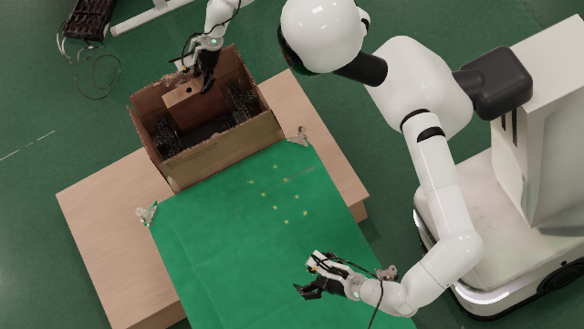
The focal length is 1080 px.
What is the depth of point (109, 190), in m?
4.274
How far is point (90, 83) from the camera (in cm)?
481.5
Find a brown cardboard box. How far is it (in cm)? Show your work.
Pixel: (209, 108)
Edges: (172, 116), (219, 91)
Span in the image = √((219 − 172)² + (116 − 91)²) = 53 px
True span ≈ 18.0 cm
Distance from the camera = focal length × true span ÷ span in the image = 1080 × 18.0 ÷ 53 = 366.8 cm
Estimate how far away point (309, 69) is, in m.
2.660
